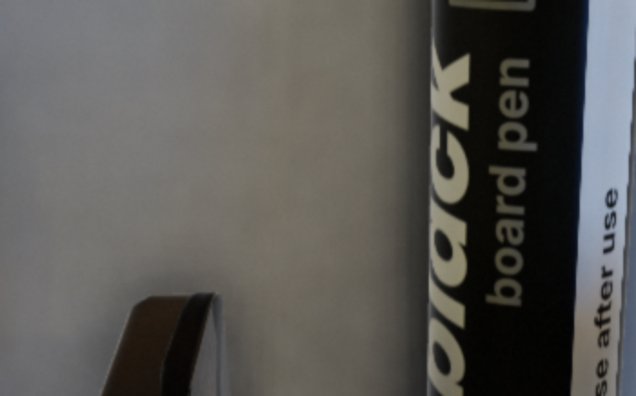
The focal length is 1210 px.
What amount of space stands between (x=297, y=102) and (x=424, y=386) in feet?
0.101

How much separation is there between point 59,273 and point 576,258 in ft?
0.169

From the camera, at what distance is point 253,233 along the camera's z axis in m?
0.118

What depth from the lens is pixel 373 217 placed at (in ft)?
0.383

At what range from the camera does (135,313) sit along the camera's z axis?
9.4cm

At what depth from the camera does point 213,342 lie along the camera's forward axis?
9.5cm

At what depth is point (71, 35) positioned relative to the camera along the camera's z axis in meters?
0.115

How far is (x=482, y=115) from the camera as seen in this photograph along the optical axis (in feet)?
0.317

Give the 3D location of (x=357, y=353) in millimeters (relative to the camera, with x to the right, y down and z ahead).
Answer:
(4, 15, 120)

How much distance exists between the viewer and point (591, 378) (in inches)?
3.99

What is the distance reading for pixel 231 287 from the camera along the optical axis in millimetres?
120

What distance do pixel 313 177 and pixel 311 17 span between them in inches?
0.60

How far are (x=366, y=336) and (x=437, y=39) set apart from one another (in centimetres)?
3.4

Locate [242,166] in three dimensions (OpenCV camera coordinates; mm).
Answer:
(-7, -3, 116)
